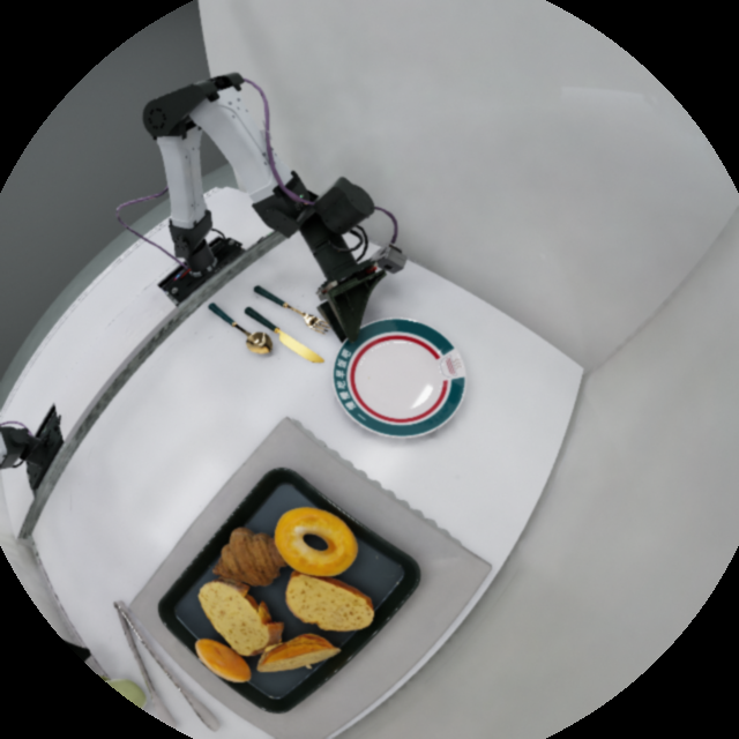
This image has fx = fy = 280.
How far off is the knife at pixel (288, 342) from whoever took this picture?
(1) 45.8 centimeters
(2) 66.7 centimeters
1
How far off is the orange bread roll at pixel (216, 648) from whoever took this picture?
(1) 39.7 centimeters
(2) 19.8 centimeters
2
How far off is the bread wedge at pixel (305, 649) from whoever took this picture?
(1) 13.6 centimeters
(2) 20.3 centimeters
2
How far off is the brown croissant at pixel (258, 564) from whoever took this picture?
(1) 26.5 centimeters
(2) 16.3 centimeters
1
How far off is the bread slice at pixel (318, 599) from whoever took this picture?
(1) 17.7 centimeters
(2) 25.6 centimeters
2
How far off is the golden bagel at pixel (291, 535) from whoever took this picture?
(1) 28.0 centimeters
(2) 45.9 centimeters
1
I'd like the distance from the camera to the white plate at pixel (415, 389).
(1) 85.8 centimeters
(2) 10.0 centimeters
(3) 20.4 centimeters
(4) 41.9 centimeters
4
